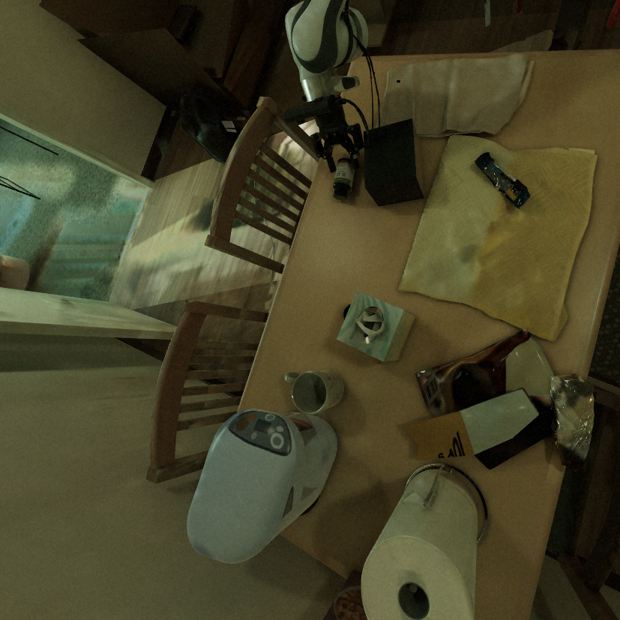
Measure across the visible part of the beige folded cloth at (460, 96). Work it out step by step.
Real size ≈ 36.2 cm
Opposite edges: (381, 104), (526, 91)
Size in pixels = √((526 − 381)² + (104 − 91)²) = 146 px
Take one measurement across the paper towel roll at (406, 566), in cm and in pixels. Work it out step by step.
Real size ≈ 15.8 cm
Opposite edges: (363, 565), (476, 570)
Size in pixels = √((476 − 363)² + (570 − 565)²) = 113 px
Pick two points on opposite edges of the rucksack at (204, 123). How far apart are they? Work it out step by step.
Real size ≈ 23.9 cm
Opposite edges: (192, 139), (218, 108)
Size in pixels = √((218 − 192)² + (139 − 108)²) = 40 px
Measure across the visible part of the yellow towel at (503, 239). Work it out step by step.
Real size ≈ 38.3 cm
Opposite edges: (480, 310), (533, 149)
Size in pixels = √((533 − 480)² + (310 − 149)²) = 169 px
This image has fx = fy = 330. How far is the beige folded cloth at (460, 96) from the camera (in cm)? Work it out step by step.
Depth = focal length × real size ÷ size in pixels = 330 × 36.2 ÷ 146 = 81.8 cm
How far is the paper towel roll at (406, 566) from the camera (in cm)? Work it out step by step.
Depth = focal length × real size ÷ size in pixels = 330 × 15.8 ÷ 113 = 46.1 cm
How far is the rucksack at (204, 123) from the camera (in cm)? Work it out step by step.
Depth = focal length × real size ÷ size in pixels = 330 × 23.9 ÷ 40 = 197.2 cm
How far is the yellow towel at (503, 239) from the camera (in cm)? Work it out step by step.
Depth = focal length × real size ÷ size in pixels = 330 × 38.3 ÷ 169 = 74.8 cm
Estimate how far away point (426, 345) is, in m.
0.765
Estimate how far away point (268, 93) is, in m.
2.177
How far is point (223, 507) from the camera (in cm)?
60.0
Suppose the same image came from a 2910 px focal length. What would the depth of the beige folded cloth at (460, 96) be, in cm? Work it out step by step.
Depth = focal length × real size ÷ size in pixels = 2910 × 36.2 ÷ 146 = 721.5 cm
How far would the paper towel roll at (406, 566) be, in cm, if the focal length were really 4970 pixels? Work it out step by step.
Depth = focal length × real size ÷ size in pixels = 4970 × 15.8 ÷ 113 = 694.9 cm
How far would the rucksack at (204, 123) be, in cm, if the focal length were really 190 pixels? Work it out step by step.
Depth = focal length × real size ÷ size in pixels = 190 × 23.9 ÷ 40 = 113.5 cm
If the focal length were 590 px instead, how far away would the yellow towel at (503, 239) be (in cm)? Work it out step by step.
Depth = focal length × real size ÷ size in pixels = 590 × 38.3 ÷ 169 = 133.7 cm
